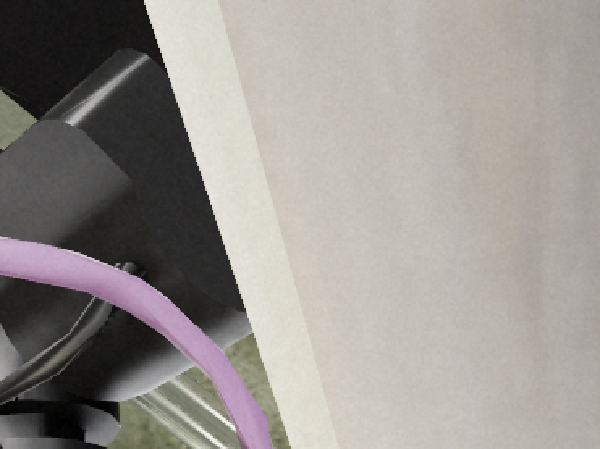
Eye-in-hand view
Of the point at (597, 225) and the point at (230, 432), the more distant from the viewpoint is the point at (230, 432).
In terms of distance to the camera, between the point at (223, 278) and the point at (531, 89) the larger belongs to the point at (223, 278).
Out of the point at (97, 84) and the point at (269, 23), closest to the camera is the point at (269, 23).
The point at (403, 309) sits 3 centimeters from the camera.
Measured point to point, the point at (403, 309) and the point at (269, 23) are 1 centimeter apart.
